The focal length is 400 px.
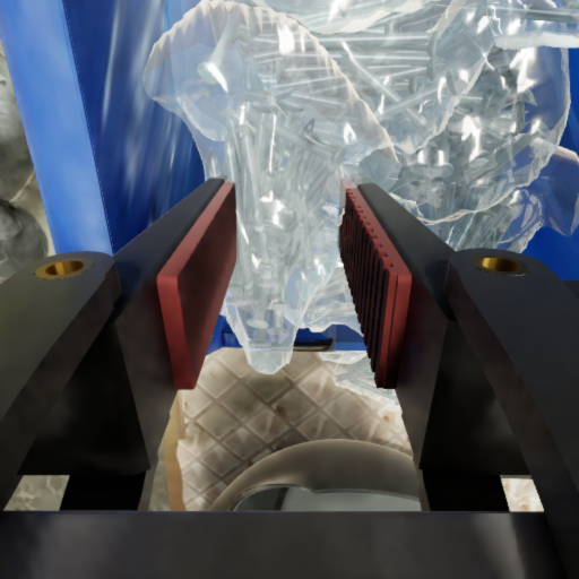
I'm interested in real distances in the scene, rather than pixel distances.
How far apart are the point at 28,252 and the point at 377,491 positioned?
1.401 m

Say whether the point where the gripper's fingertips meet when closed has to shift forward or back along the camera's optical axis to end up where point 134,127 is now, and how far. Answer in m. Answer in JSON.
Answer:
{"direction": "back", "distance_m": 0.032}

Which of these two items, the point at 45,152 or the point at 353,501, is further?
the point at 353,501

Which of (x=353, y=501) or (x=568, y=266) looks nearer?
(x=568, y=266)

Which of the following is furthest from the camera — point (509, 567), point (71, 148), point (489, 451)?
point (71, 148)

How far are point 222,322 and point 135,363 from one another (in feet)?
0.393

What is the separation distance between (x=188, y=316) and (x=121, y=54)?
61 millimetres

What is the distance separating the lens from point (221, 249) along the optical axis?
3.59 inches

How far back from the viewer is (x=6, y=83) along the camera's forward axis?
3.485ft

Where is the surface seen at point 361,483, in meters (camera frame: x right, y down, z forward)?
(0.035, 0.096, 0.196)

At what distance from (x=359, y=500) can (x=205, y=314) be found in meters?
0.257

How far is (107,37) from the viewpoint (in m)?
0.079

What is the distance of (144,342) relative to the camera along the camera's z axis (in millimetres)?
52

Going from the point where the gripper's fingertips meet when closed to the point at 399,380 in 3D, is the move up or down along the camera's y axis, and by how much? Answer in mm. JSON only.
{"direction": "down", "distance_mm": 37}

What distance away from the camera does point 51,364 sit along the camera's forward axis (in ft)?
0.103

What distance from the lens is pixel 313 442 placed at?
24.4cm

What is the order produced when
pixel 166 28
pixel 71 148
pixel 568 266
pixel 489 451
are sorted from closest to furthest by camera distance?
pixel 489 451 → pixel 71 148 → pixel 166 28 → pixel 568 266

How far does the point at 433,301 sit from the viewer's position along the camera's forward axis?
48mm

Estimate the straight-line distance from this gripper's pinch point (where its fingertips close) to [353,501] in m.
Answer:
0.237

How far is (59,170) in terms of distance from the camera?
0.247 ft

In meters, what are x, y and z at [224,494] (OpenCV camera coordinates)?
(-0.038, 0.119, 0.230)

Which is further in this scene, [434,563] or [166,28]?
[166,28]

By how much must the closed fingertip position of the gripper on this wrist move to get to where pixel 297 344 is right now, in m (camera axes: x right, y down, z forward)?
(0.004, 0.046, 0.045)

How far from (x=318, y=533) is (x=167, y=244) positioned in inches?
2.08

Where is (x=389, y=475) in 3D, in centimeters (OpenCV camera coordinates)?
(5.2, 9.6, 20.5)

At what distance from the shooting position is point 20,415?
0.027m

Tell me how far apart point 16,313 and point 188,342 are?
28 mm
